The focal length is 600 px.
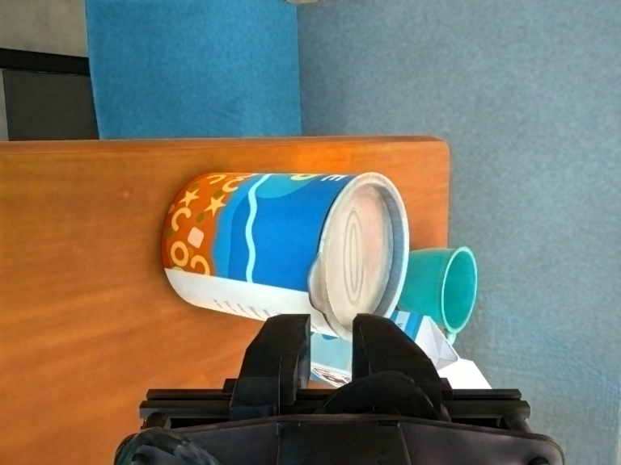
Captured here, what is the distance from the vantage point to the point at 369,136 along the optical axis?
15.52 inches

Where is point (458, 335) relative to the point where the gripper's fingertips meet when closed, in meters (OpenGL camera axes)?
(0.148, -0.070, -0.427)

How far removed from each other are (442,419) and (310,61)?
518 millimetres

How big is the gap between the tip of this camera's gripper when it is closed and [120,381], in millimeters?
98

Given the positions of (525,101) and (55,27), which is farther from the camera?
(55,27)

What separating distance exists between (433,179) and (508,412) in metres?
0.32

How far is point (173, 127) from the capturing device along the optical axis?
49.5cm

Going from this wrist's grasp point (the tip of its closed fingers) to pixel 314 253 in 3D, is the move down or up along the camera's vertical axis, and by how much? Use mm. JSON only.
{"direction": "up", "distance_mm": 30}

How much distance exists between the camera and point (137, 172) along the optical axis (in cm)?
23.9

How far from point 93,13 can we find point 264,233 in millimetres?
298

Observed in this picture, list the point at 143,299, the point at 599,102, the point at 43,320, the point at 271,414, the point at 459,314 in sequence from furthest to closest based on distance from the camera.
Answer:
the point at 599,102
the point at 459,314
the point at 143,299
the point at 43,320
the point at 271,414

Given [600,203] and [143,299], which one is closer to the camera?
[143,299]

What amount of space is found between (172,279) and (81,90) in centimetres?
78.3

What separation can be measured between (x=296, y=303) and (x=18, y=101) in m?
0.79

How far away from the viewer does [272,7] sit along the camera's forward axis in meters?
0.58

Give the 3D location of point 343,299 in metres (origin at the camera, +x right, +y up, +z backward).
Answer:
(0.012, -0.025, -0.226)

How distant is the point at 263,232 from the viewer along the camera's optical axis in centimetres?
21.8

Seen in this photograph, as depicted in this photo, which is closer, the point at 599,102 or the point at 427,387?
the point at 427,387

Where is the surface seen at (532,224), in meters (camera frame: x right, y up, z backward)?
(0.215, 0.007, -0.580)

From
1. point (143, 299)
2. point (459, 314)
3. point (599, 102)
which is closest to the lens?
point (143, 299)

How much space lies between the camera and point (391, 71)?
58.8 centimetres

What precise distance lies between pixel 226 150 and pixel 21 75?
0.72 meters

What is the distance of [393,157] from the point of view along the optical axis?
403mm

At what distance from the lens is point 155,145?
250 mm

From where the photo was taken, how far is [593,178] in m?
0.56

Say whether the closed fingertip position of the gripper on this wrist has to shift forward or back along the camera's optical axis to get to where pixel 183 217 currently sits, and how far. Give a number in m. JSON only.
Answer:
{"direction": "forward", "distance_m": 0.050}

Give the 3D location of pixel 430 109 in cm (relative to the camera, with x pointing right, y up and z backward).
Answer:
(11.7, 12.1, -58.4)
